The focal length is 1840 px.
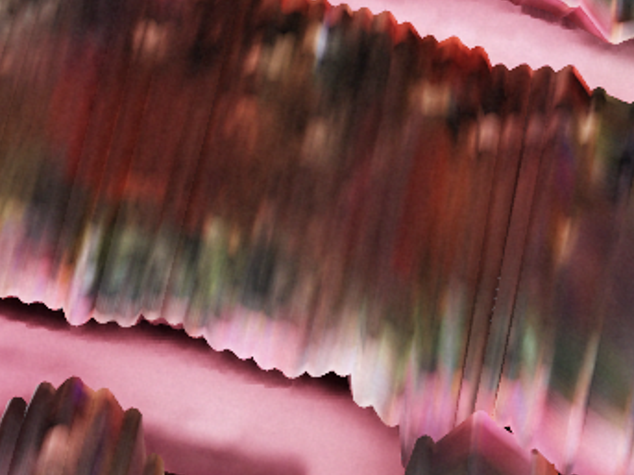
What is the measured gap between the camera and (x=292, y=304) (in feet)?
0.985

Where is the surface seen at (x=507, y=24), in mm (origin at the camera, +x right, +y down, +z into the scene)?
(35, -39, 334)

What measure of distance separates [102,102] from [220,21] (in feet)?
0.083

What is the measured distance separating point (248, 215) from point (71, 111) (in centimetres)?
3.4

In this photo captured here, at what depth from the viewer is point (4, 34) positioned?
0.310 meters

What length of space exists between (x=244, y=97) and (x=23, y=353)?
0.057 m

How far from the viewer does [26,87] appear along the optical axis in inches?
12.02

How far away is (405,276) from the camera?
0.305 m

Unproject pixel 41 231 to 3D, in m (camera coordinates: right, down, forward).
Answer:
(-0.044, -0.001, 0.299)

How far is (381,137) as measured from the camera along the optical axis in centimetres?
31.1

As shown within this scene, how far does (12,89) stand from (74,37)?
14 mm

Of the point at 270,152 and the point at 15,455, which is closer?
the point at 15,455

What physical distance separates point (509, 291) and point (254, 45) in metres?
0.060

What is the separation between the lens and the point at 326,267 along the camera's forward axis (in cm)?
30.3

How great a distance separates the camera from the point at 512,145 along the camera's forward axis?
0.312 meters

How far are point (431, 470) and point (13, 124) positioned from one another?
88 millimetres

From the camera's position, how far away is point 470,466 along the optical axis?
0.958ft

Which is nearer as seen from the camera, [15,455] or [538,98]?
[15,455]

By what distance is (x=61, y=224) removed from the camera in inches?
11.84

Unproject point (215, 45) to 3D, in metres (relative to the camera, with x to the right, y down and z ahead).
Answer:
(-0.017, -0.033, 0.314)
